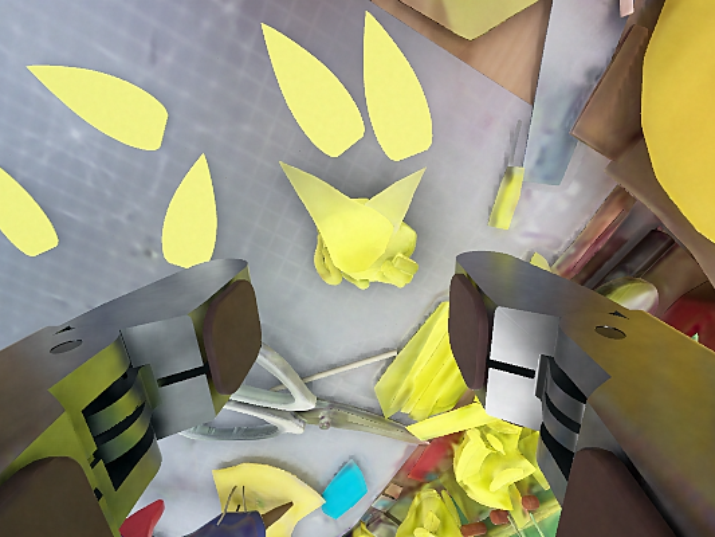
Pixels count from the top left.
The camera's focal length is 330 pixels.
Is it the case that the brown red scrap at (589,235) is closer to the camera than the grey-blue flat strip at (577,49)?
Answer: No.
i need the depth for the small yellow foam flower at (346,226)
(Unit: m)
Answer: About 0.135 metres.
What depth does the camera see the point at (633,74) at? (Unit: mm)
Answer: About 130 millimetres.
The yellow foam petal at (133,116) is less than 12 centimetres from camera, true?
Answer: No.
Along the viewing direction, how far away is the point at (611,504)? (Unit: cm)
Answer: About 3.8 centimetres.
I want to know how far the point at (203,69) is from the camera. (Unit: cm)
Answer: About 14.6 centimetres.
